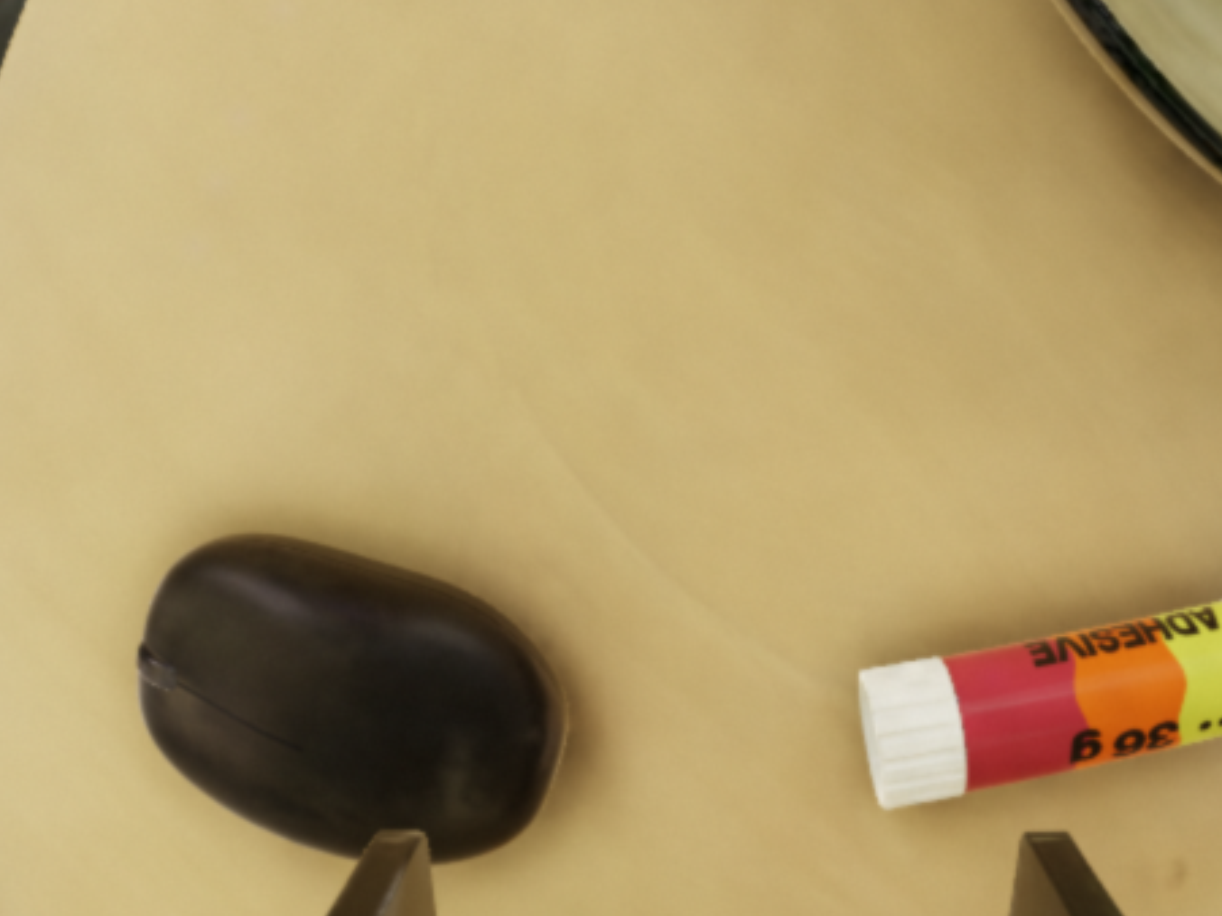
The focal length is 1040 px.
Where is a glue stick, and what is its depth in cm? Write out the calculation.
Pixel: (952, 711)
Opposite edges: (1052, 636), (1078, 769)
Size in the image = √((1078 − 1052)² + (769 − 636)²) = 136 px
Actual size ≈ 2.7 cm
Depth = focal length × actual size / size in the image = 1040 × 2.7 / 136 = 20.6 cm
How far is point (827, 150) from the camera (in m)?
0.194
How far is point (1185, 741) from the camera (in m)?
0.194
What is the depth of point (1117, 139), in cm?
19.3
